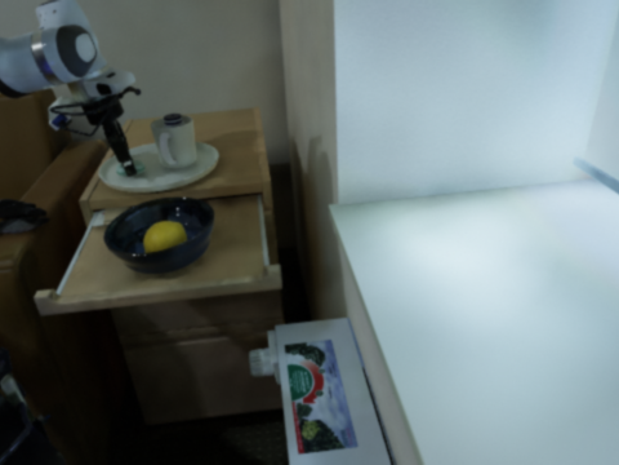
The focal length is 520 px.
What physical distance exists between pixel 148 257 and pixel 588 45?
2.407 feet

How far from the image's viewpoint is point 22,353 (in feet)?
3.25

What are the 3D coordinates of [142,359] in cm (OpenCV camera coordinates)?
(-40.3, 30.6, 122.5)

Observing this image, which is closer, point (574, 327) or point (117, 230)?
point (574, 327)

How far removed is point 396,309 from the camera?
615 mm

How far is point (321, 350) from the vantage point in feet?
2.62

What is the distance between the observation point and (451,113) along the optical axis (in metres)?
0.81

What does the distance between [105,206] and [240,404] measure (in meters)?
0.64

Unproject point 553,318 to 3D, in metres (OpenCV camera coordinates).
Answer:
(0.273, 0.096, 0.591)

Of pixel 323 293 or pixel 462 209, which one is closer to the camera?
pixel 462 209

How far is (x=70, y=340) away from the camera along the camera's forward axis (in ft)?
3.62

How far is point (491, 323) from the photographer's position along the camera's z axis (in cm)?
58.7

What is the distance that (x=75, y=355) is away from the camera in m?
1.12

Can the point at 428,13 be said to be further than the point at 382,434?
Yes

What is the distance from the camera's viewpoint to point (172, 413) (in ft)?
4.35

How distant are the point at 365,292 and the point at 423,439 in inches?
8.63

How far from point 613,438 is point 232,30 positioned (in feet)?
4.88
